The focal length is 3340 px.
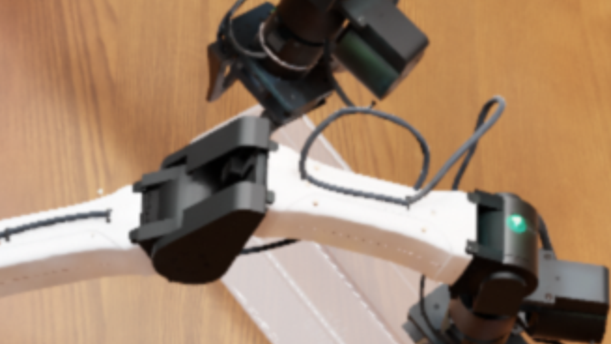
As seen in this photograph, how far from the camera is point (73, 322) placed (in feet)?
9.753

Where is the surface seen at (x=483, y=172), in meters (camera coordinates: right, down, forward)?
(0.172, 0.001, 3.231)

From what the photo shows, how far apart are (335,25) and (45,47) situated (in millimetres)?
373

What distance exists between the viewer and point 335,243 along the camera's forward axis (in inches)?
104.98

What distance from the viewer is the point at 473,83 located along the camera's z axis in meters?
3.288

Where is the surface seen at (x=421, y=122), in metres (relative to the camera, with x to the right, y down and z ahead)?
(0.112, -0.048, 3.237)

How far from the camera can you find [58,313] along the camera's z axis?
2.973 m

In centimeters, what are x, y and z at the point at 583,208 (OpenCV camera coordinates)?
(27.2, 3.6, 325.1)

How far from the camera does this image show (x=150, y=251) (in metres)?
2.667

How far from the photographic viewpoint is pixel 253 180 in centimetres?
263.3

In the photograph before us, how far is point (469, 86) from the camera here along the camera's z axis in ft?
10.773

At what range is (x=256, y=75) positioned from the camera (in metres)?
2.919

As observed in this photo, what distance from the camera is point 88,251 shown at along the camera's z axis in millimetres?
2688

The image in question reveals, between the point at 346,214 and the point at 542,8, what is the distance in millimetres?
792
